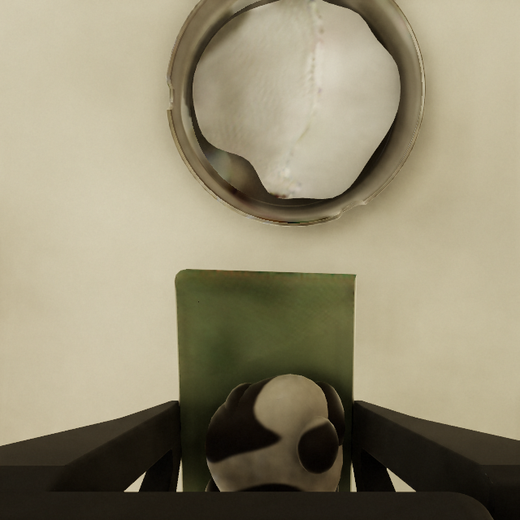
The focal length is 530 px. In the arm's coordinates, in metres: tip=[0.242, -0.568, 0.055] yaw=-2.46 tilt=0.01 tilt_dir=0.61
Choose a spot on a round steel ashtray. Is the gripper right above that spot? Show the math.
Round steel ashtray: pixel (257, 113)
Spot straight below the gripper: (265, 327)
Offset right in the picture: about -0.002 m
Offset up in the picture: about 0.083 m
Picture right, in the arm's axes = (cos(yaw), sin(yaw)) = (cos(-2.46), sin(-2.46)) = (-0.777, -0.630)
Picture up, in the arm's axes = (-sin(yaw), cos(yaw)) = (0.630, -0.777)
Move = offset right * picture right + offset up * picture up = -0.002 * (-0.777, -0.630) + 0.083 * (0.630, -0.777) = (0.054, -0.063) m
Goal = tip + move = (0.242, -0.568) + (0.054, -0.063) = (0.296, -0.631) m
Distance to move = sqrt(0.054^2 + (-0.063)^2) = 0.083 m
Lined up (within 0.02 m)? 0.083 >= 0.02, so no
